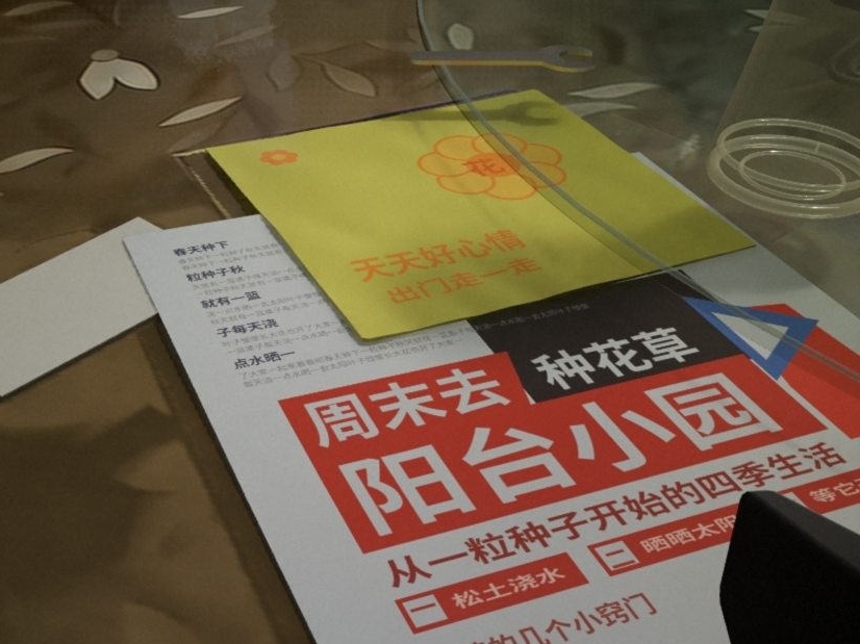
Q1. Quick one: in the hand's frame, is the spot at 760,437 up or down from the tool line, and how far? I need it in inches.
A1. down 4.9 in

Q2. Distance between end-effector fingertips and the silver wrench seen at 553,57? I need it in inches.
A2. 16.6 in

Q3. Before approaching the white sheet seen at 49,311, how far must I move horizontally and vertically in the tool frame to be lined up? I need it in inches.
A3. left 2.8 in and down 4.6 in

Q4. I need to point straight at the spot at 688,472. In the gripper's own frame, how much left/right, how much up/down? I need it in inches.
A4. right 4.4 in and down 4.9 in

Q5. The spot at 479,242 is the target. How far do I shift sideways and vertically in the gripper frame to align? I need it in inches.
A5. right 2.9 in and down 4.5 in

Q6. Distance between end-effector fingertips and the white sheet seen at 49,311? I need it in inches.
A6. 11.2 in

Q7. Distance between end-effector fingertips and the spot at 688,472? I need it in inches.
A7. 9.3 in

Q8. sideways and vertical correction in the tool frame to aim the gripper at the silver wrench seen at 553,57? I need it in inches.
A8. right 4.8 in and down 3.3 in

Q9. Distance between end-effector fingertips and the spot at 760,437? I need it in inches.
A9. 10.2 in

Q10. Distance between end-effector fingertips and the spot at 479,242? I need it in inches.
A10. 12.6 in

